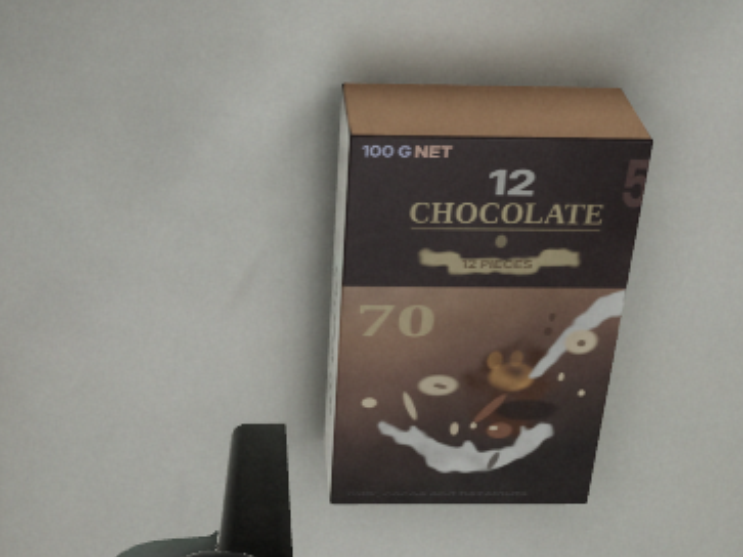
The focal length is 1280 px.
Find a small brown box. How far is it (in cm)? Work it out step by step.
Pixel: (484, 273)
Opposite edges: (331, 288), (623, 303)
Apparent size = √((623 - 331)² + (303 - 288)²) = 292 px
Actual size ≈ 4.8 cm
Depth = focal length · actual size / apparent size = 1280 · 4.8 / 292 = 21.0 cm
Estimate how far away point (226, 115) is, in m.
0.213
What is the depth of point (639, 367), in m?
0.242
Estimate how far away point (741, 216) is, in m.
0.226
